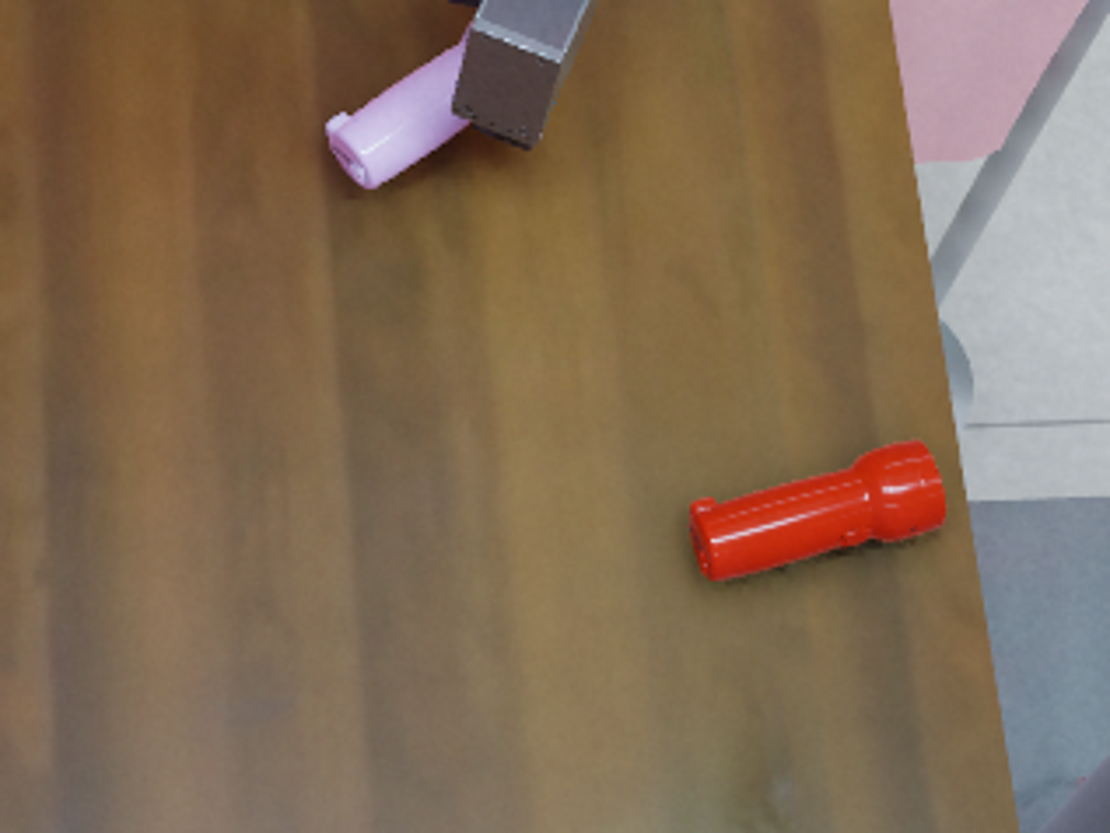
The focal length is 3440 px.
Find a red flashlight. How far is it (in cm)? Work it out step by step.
Position in the image: (803, 530)
Edges: (693, 542), (941, 480)
Apparent span = sqrt((941 - 693)^2 + (542 - 480)^2) = 256 px
Physical span: about 12.2 cm
Depth = focal length * physical span / apparent span = 3440 * 12.2 / 256 = 163.9 cm
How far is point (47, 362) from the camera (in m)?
1.64
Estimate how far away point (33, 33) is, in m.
1.72
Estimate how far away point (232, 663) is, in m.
1.58
